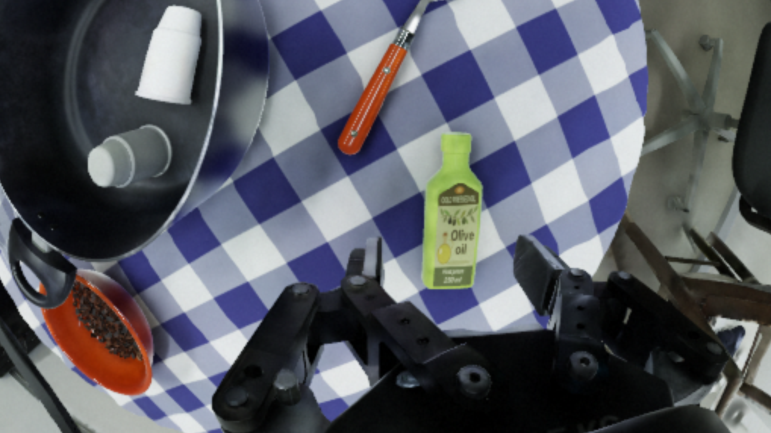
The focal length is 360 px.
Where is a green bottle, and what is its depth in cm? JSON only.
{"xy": [447, 218], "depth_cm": 25.1}
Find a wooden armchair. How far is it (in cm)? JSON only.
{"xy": [739, 336], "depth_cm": 57.3}
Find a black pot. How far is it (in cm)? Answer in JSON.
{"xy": [52, 115], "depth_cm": 23.5}
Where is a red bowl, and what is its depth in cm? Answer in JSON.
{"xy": [115, 379], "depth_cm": 28.4}
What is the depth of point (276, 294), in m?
0.299
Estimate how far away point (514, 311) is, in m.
0.306
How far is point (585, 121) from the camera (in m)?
0.265
